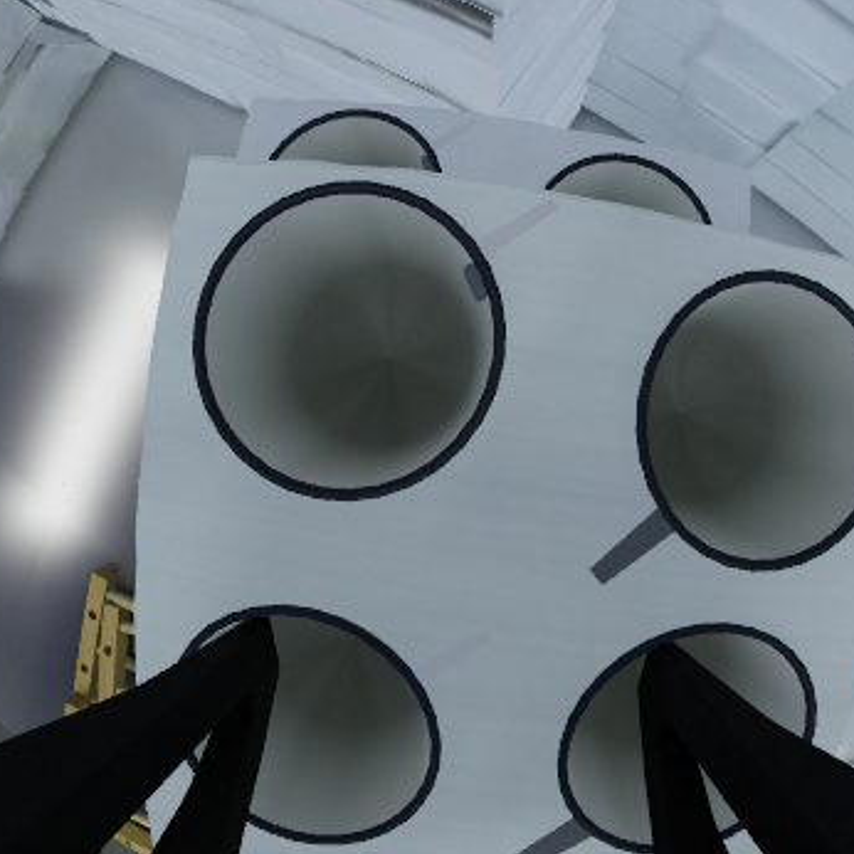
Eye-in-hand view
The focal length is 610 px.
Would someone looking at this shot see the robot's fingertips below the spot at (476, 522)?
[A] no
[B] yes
B

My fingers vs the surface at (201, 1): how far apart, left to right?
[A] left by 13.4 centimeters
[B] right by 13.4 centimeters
A

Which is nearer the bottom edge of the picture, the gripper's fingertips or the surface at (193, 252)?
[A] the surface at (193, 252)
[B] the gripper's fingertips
B

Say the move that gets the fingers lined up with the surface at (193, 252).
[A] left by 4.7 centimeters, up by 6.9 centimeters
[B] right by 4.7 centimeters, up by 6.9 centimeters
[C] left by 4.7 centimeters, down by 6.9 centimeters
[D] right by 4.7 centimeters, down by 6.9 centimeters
A

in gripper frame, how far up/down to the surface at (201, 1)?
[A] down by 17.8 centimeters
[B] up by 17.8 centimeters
B

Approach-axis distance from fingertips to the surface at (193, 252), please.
2.0 centimeters.

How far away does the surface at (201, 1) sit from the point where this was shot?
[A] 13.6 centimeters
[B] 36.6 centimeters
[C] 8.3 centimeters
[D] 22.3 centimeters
D

